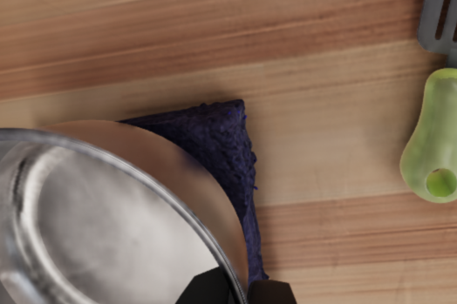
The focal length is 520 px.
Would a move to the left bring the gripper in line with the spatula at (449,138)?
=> No
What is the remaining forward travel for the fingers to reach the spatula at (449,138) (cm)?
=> 2.9 cm
